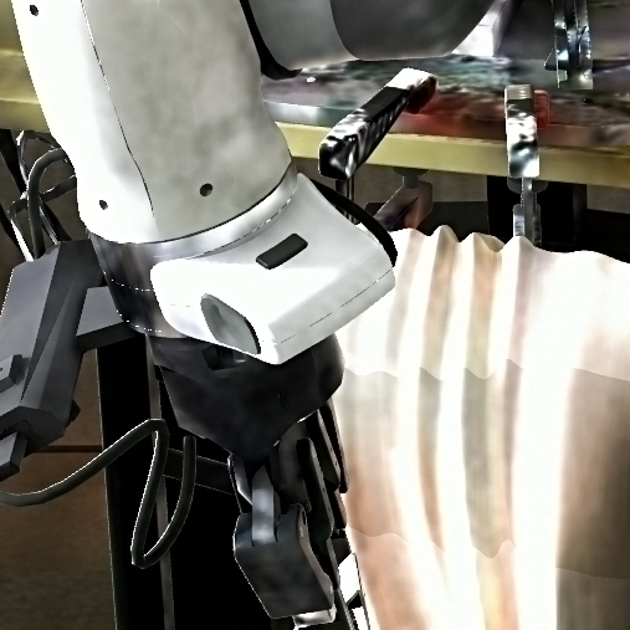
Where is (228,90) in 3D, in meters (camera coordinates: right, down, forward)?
(-0.034, -0.087, 1.466)

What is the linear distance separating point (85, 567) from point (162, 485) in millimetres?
1307

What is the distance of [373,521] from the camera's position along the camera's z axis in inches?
71.31

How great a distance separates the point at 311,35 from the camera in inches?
59.84

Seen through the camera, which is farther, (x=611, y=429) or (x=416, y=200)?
(x=416, y=200)

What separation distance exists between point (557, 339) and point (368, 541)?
0.460 feet

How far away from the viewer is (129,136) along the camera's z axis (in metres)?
1.460

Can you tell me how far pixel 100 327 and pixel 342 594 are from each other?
0.163 metres

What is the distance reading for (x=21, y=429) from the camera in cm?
150.0

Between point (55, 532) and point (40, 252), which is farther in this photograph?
point (55, 532)

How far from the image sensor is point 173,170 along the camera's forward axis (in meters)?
1.471

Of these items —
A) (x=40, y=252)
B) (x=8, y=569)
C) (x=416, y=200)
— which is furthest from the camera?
(x=8, y=569)

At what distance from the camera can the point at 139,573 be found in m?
1.851

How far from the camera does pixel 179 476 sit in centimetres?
183.9

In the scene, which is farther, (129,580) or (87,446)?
(87,446)

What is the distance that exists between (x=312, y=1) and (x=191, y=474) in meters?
0.195

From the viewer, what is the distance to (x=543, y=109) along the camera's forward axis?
2176 millimetres

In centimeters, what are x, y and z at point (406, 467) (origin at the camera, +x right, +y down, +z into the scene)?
(4.4, 7.2, 179.4)

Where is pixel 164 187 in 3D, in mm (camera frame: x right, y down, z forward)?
(-59, -50, 1475)

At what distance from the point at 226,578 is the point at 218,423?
3.126ft

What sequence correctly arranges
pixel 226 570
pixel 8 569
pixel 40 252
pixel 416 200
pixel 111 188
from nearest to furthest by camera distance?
1. pixel 111 188
2. pixel 40 252
3. pixel 416 200
4. pixel 226 570
5. pixel 8 569

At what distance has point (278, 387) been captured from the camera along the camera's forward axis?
1529mm

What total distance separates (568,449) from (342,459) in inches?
6.47
